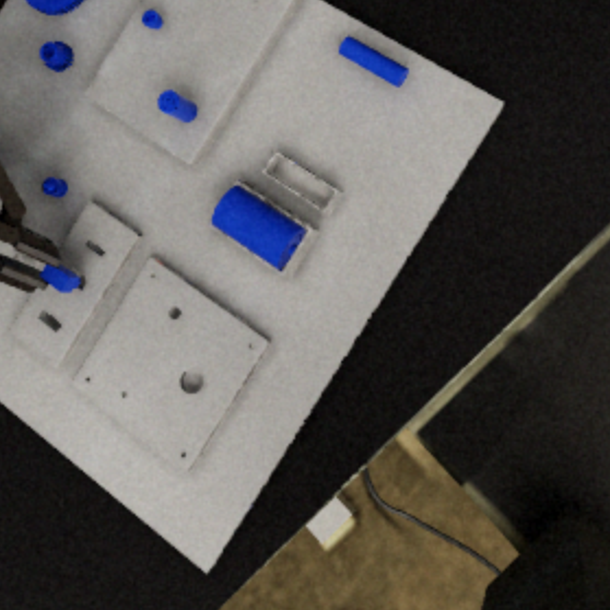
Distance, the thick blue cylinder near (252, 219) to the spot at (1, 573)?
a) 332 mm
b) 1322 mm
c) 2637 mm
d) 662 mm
a) 332 mm
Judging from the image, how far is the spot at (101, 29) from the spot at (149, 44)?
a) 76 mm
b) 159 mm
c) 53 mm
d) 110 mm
c) 53 mm
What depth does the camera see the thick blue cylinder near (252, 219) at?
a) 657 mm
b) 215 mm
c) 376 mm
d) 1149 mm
a) 657 mm
